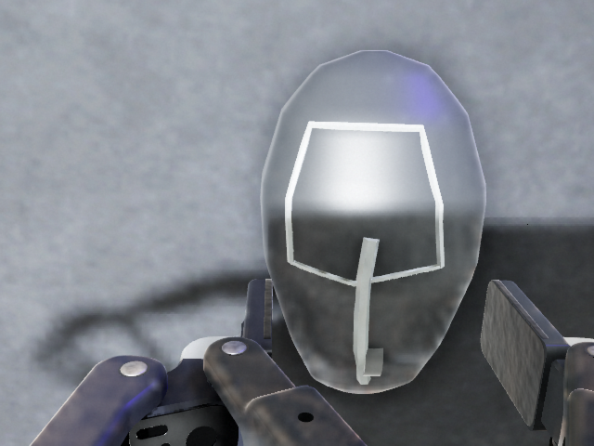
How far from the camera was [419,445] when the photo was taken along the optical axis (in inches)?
10.23

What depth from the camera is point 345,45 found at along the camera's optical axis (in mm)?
207

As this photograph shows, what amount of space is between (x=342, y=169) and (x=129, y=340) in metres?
0.114

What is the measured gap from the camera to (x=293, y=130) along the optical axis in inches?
7.70

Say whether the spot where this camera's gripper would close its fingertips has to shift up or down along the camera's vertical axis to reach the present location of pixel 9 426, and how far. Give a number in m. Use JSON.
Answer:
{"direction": "down", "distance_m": 0.061}

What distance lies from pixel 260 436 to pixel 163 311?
0.150m

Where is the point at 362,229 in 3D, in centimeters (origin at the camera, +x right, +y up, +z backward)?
(2.0, -0.2, -18.7)

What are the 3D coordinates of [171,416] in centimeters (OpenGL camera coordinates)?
(-2.3, -3.5, -11.3)

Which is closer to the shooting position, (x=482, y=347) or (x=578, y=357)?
(x=578, y=357)

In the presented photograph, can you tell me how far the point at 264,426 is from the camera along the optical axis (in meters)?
0.094

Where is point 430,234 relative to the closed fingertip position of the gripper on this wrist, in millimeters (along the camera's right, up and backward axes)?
(19, 19, -16)

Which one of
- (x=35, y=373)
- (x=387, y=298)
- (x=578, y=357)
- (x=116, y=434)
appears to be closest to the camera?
(x=116, y=434)

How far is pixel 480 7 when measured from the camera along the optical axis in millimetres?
204

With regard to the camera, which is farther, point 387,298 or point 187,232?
point 187,232

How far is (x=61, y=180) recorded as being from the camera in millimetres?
221

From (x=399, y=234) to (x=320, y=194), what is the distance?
2.7 centimetres

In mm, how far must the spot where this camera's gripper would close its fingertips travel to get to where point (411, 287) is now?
26

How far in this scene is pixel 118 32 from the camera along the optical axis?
0.672ft

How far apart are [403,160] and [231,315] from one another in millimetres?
95

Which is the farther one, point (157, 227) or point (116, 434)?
point (157, 227)

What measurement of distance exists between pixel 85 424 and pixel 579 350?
0.309 feet

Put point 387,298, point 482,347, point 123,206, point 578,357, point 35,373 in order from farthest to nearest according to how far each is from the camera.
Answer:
point 35,373 > point 123,206 > point 387,298 > point 482,347 > point 578,357

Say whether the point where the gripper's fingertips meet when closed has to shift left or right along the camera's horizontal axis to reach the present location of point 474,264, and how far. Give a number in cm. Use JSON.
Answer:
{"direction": "right", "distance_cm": 3.7}

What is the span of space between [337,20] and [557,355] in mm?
127

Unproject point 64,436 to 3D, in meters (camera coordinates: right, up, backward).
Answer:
(-0.036, -0.033, -0.096)

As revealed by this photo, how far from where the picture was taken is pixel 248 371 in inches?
4.45

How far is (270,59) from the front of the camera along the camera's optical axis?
208 millimetres
